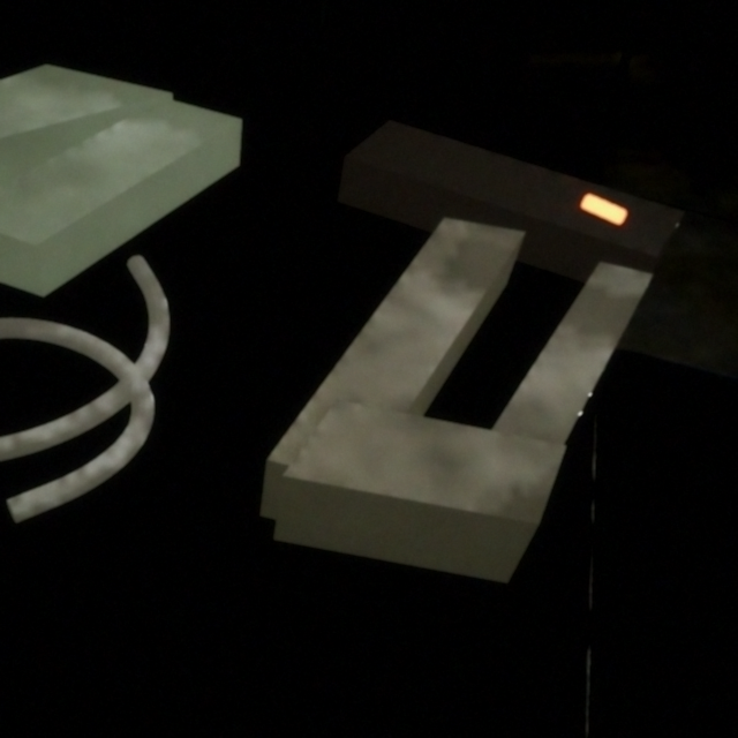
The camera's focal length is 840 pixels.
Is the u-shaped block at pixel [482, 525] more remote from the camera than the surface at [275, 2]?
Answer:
no
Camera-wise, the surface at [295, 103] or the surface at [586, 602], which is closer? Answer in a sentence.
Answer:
The surface at [586, 602] is closer to the camera.
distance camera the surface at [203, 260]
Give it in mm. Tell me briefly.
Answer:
Approximately 420 mm.
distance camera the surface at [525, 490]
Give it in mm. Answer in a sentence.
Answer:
The camera is 298 mm from the surface at [525, 490].
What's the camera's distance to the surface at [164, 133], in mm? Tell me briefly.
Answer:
Around 441 mm.
